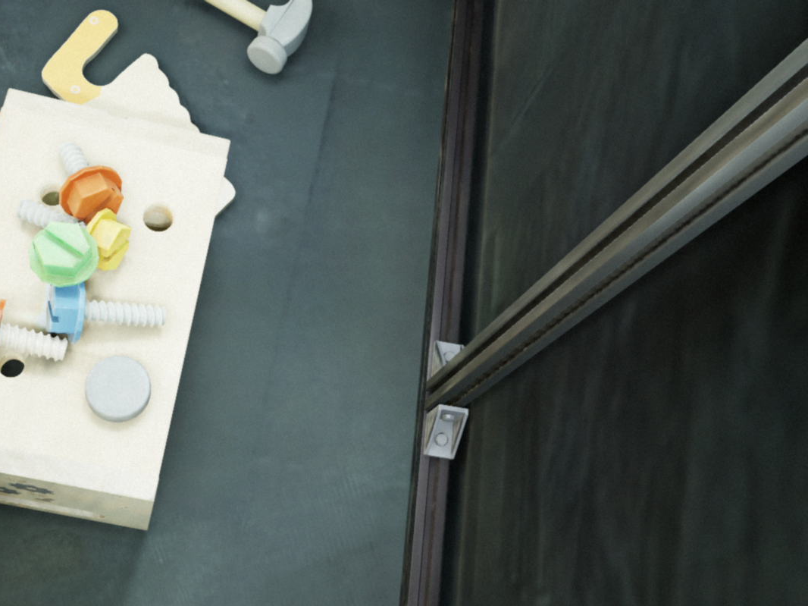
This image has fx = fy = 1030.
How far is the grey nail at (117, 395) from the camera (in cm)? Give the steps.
True size ≈ 3.3 cm
Edge pixels: (117, 355), (117, 422)
Apparent size = 422 - 355 = 67 px
Depth = focal length · true size / apparent size = 1030 · 3.3 / 67 = 50.7 cm
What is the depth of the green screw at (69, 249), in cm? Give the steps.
True size ≈ 3.3 cm
Edge pixels: (39, 278), (88, 232)
Apparent size = √((88 - 39)² + (278 - 232)²) = 67 px
Depth = focal length · true size / apparent size = 1030 · 3.3 / 67 = 50.7 cm
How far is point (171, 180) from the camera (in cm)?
56.3
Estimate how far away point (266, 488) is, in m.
0.65
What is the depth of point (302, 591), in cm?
63.0
